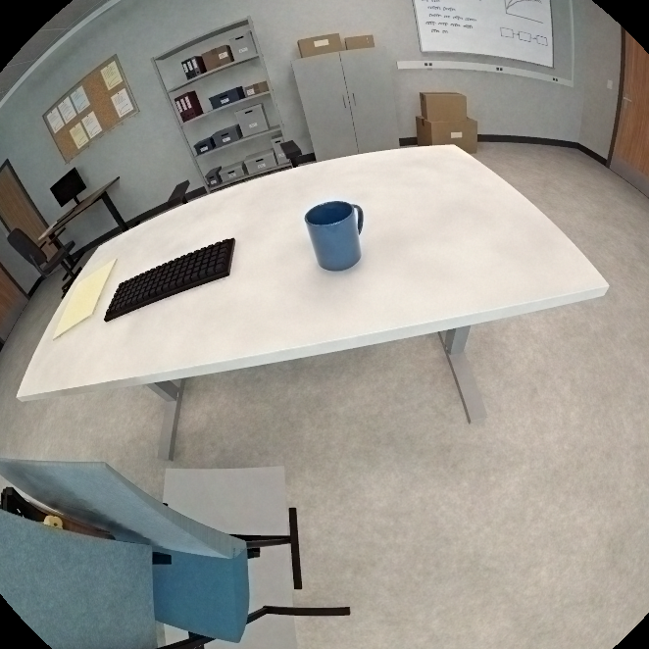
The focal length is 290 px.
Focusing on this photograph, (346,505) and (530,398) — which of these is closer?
(346,505)

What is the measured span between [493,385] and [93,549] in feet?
4.188

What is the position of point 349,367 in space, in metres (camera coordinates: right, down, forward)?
(0.104, 0.177, 1.198)

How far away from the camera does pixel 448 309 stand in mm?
385

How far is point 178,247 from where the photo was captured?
27.60 inches

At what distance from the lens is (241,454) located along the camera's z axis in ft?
3.420

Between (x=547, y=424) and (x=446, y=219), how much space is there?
0.891m

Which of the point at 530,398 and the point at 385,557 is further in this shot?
the point at 530,398

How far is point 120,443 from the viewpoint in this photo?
1.170 metres

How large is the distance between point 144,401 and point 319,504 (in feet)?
3.489

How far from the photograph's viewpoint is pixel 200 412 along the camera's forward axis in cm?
120.6

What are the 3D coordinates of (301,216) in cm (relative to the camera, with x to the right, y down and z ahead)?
(-5.4, -25.0, 63.9)

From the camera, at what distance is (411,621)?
0.534 meters

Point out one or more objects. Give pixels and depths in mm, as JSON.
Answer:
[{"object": "mug", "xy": [337, 252], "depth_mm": 446}, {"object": "computer keyboard", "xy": [220, 260], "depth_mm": 559}]

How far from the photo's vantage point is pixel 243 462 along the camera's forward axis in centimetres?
102.0

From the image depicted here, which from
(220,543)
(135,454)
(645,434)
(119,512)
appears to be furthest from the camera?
(135,454)

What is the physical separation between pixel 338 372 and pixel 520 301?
0.893 meters

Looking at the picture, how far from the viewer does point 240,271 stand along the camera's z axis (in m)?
0.550
